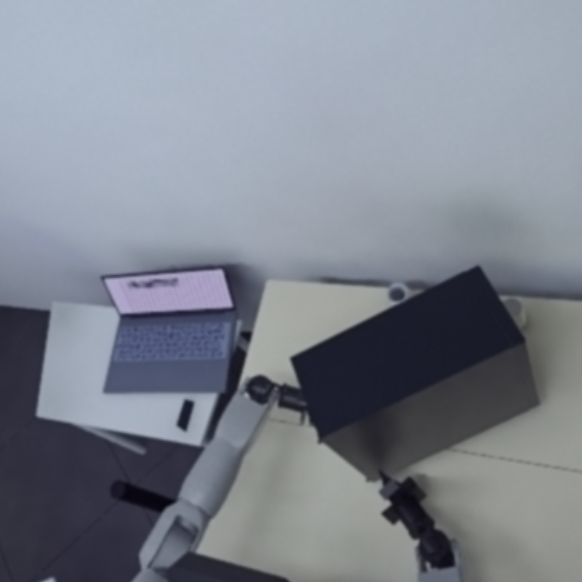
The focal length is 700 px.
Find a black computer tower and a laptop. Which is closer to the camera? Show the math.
Black computer tower: pixel (363, 389), depth ≈ 139.5 cm
Laptop: pixel (183, 353), depth ≈ 228.9 cm
Compare the depths: 139.5 < 228.9
Answer: black computer tower
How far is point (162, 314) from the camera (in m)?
2.397
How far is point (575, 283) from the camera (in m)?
1.864
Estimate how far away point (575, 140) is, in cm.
134.2
